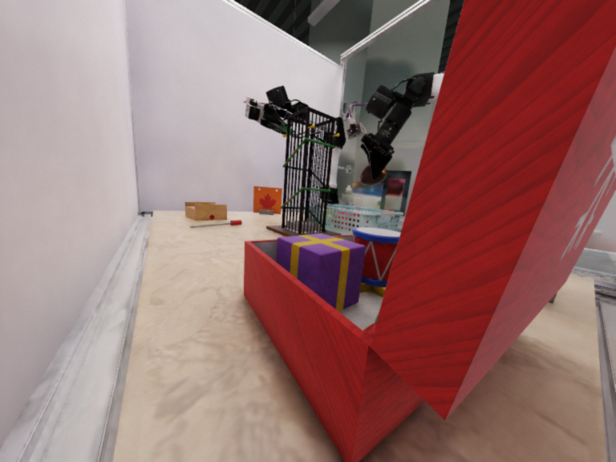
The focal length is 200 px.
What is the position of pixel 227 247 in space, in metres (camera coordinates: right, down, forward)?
(-0.165, 0.034, 0.413)

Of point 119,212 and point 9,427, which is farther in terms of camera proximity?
point 119,212

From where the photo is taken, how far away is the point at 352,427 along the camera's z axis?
0.290 ft

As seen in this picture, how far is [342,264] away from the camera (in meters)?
0.19

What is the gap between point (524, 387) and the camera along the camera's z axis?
0.14 m

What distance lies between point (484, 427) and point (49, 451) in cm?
22.8

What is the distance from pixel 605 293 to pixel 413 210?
61.9cm

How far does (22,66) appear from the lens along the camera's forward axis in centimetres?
13.4

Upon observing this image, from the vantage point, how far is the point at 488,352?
0.06 metres

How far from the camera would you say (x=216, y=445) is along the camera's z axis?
0.317 ft

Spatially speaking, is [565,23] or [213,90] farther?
[213,90]

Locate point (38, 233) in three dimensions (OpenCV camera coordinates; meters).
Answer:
(-0.189, 0.002, 0.141)

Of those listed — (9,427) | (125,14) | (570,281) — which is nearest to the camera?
(9,427)

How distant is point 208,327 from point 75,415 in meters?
0.08

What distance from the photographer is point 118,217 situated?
421 millimetres

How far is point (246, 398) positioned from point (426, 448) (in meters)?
0.10

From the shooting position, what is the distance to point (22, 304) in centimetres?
12.1
